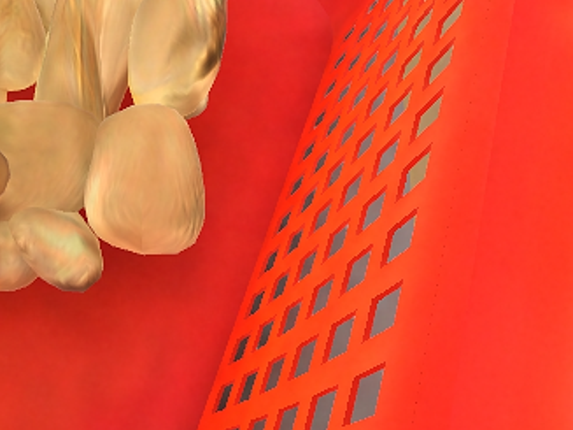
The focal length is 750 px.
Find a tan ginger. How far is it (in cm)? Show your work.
Position in the image: (60, 148)
Edges: (61, 101), (88, 287)
Span in the image = sqrt((88 - 61)^2 + (287 - 101)^2) = 188 px
True span: about 3.7 cm
Distance from the camera = focal length * true span / span in the image = 750 * 3.7 / 188 = 14.8 cm
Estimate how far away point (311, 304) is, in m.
0.125
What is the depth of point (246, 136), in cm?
19.6
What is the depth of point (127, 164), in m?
0.145
